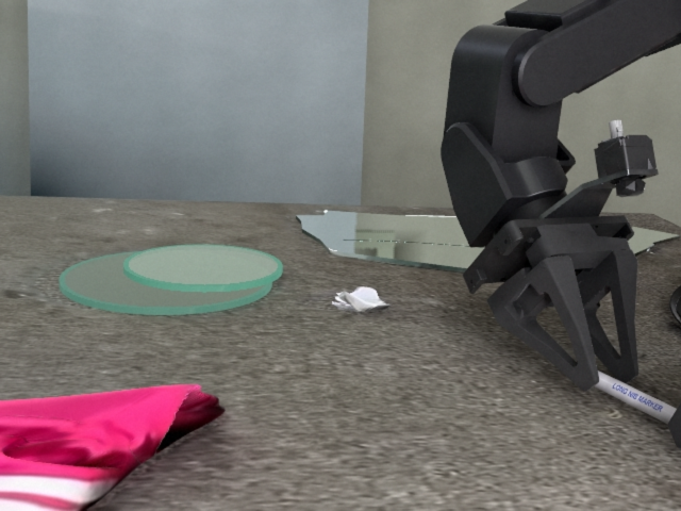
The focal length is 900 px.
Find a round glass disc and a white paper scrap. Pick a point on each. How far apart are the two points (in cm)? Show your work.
Round glass disc: at (233, 270), depth: about 74.1 cm
White paper scrap: at (362, 301), depth: about 69.3 cm
Difference across the image: about 11.1 cm
Depth difference = 74.1 - 69.3 = 4.8 cm
Straight-line distance = sqrt(difference across the image^2 + depth difference^2) = sqrt(11.1^2 + 4.8^2) = 12.1 cm
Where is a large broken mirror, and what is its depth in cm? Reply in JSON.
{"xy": [364, 242], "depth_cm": 89.2}
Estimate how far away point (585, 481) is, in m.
0.455
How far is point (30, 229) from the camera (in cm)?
86.4
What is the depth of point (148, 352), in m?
0.581
